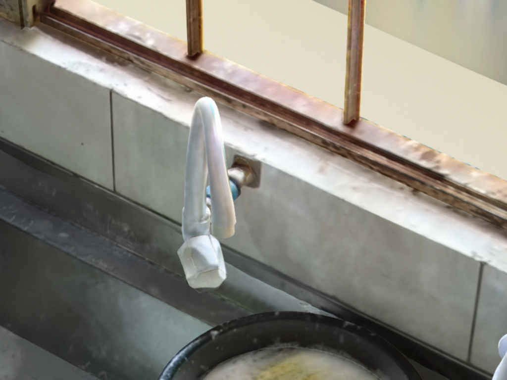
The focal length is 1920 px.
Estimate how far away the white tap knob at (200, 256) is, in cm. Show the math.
Real span ≈ 5.6 cm
Endpoints: (195, 236), (209, 290)
Apparent span = √((209 − 195)² + (290 − 236)²) = 56 px
Distance from the camera = focal length × real span ÷ apparent span = 1920 × 5.6 ÷ 56 = 192.0 cm
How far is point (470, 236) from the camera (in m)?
1.88
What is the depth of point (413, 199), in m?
1.91
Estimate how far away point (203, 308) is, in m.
2.12
